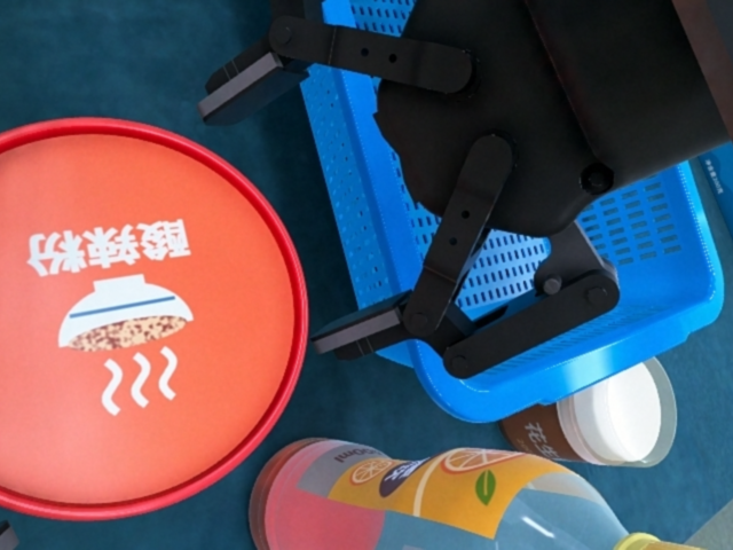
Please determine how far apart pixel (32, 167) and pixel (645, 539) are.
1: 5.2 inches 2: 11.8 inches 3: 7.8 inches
3: 7.8 inches
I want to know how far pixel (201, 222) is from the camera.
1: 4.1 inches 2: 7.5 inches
2: 7.5 inches
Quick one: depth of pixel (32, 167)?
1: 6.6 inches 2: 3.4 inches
1: 6.6 inches
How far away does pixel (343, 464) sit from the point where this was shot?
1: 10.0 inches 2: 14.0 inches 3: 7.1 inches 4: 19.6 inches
1: 10.0 inches
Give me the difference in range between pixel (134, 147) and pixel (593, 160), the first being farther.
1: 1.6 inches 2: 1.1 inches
2: 1.1 inches
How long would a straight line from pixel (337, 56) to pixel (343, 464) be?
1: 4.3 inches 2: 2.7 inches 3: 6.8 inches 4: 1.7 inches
3: 6.8 inches
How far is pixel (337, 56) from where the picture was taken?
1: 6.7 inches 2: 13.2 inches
1: 6.7 inches
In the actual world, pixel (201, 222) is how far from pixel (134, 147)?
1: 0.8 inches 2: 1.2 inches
2: 1.2 inches
